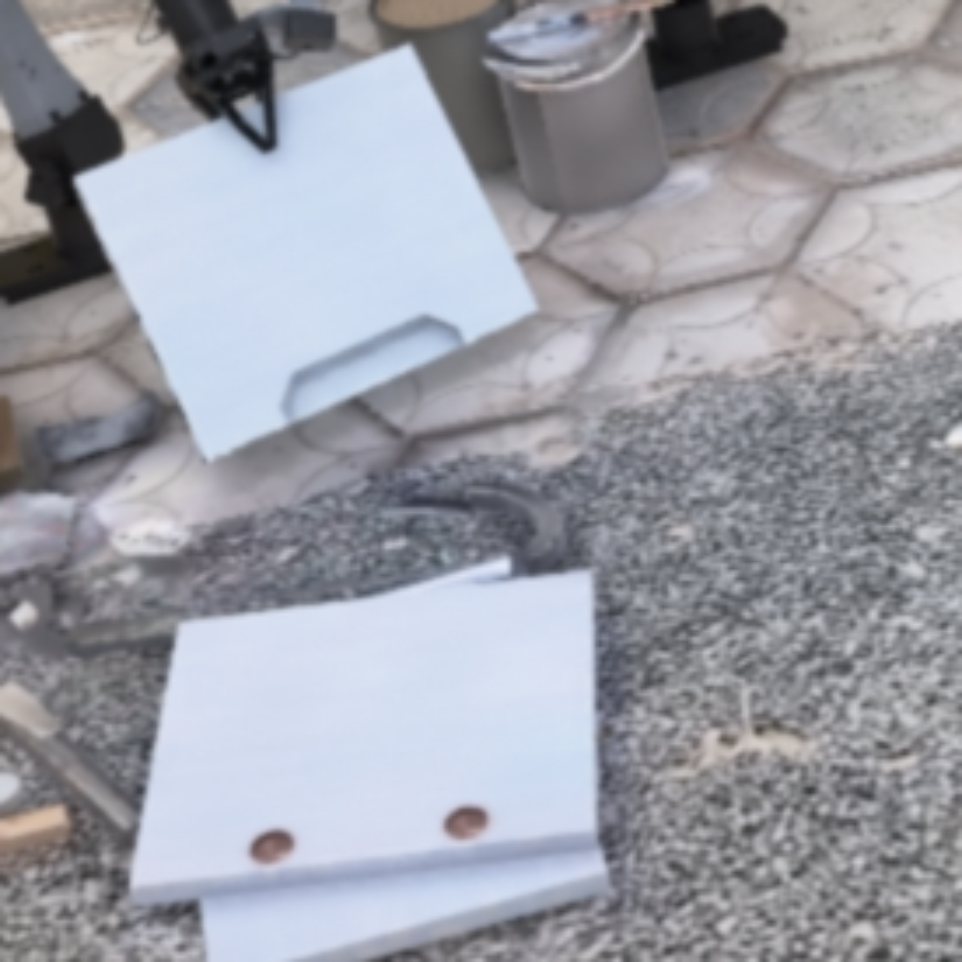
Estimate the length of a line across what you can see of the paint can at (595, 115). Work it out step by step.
Real size ≈ 13.4 cm
Opposite edges: (511, 133), (654, 103)
Size in the image = √((654 - 511)² + (133 - 103)²) = 146 px
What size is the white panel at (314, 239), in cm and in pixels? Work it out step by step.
Real size ≈ 31.0 cm
Opposite edges: (136, 321), (471, 168)
Size in the image = √((471 - 136)² + (321 - 168)²) = 368 px
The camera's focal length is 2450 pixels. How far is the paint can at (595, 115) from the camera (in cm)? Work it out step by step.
Distance from the camera = focal length × real size / size in the image = 2450 × 13.4 / 146 = 224.9 cm
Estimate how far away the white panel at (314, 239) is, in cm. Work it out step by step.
Distance from the camera = focal length × real size / size in the image = 2450 × 31.0 / 368 = 206.4 cm
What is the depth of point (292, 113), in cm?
206.1
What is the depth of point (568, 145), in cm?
223.2
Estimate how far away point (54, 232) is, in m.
2.31
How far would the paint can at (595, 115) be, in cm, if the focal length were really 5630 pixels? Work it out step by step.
Distance from the camera = focal length × real size / size in the image = 5630 × 13.4 / 146 = 516.7 cm
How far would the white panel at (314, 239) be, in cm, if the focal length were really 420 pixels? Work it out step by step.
Distance from the camera = focal length × real size / size in the image = 420 × 31.0 / 368 = 35.4 cm
